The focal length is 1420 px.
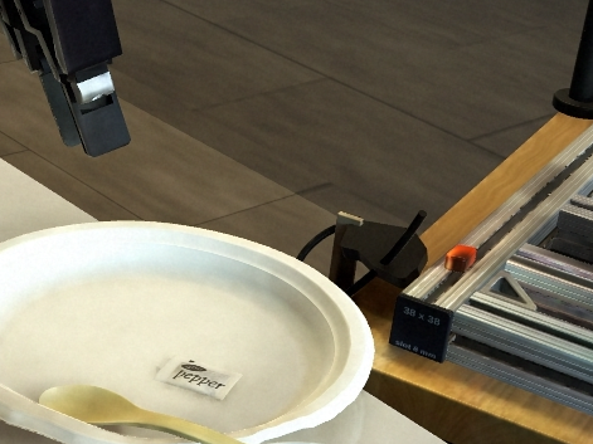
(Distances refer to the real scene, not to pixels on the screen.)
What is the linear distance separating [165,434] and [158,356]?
0.07 m

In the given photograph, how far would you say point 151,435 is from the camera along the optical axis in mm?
660

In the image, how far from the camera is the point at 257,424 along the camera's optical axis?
67.8 centimetres

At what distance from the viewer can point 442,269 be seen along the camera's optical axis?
0.93 metres

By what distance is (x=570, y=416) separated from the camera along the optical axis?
85.2cm

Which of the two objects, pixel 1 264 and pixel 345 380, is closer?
pixel 345 380

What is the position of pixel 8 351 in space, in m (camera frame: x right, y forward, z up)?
(-0.145, 0.710, -0.065)

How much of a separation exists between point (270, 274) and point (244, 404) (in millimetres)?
111

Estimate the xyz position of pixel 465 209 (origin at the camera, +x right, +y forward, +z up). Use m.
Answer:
(0.130, 1.092, 0.010)

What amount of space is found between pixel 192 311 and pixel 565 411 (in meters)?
0.25

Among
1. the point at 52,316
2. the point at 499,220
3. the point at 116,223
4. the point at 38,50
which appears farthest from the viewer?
the point at 499,220

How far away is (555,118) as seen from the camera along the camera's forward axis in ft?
4.20

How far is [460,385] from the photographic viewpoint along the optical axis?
0.87 metres

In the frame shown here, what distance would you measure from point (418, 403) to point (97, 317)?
0.736 feet

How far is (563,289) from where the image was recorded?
3.068ft

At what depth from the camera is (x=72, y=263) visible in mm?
784

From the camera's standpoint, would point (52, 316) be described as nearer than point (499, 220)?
Yes
